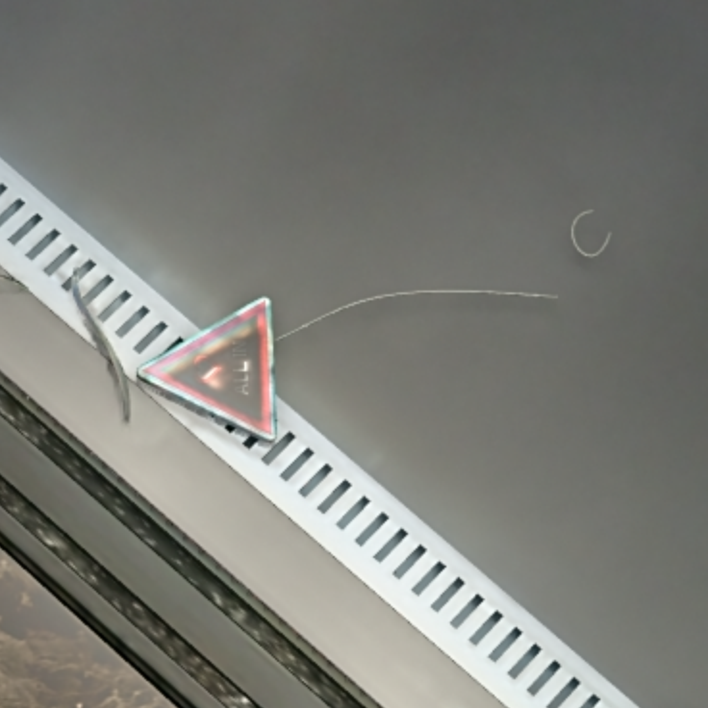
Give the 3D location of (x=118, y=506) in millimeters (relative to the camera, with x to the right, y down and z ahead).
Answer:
(-102, 66, 1309)

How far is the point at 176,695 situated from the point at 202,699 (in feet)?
0.039

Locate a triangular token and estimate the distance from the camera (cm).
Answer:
(195,376), 132.2 cm

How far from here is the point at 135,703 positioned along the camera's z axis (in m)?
1.271

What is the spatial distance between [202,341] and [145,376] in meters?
0.030

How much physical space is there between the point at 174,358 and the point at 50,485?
7.8cm

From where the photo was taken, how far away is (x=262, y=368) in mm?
1325

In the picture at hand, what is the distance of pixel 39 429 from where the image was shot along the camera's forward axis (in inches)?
52.01

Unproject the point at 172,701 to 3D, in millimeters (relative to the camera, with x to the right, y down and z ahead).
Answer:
(-78, 148, 1286)

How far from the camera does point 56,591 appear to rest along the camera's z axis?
129.7 centimetres

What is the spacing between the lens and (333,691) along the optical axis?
128.1cm

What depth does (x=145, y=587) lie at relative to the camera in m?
1.292

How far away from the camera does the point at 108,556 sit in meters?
1.296

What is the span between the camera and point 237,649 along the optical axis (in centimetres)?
128.3
